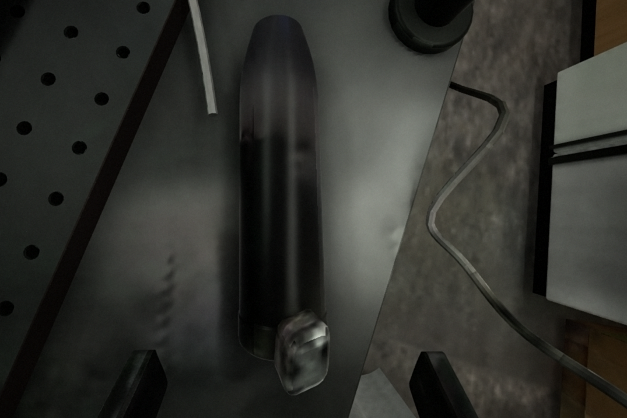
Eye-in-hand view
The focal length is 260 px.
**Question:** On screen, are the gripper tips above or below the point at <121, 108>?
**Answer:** below

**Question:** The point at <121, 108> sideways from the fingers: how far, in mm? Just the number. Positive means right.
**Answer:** -79

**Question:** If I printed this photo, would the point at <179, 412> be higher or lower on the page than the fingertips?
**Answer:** lower

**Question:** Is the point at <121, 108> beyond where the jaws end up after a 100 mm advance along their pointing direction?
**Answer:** no

